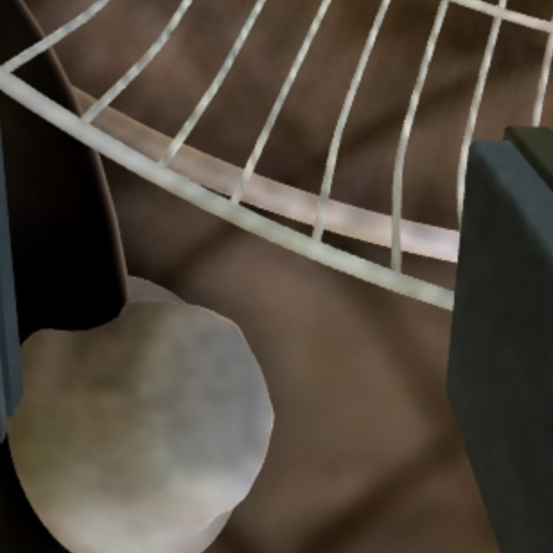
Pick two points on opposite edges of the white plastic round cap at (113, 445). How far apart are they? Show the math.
Real size: about 4.2 cm
Edges: (27, 497), (256, 361)
Apparent size = sqrt((256 - 27)^2 + (497 - 361)^2) = 266 px
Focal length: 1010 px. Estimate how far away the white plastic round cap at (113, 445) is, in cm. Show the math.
Depth = focal length * real size / apparent size = 1010 * 4.2 / 266 = 15.9 cm
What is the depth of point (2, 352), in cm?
8.1
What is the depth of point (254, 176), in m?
0.171
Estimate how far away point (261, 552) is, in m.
0.194
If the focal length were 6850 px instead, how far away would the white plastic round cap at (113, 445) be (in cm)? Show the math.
Depth = focal length * real size / apparent size = 6850 * 4.2 / 266 = 108.2 cm
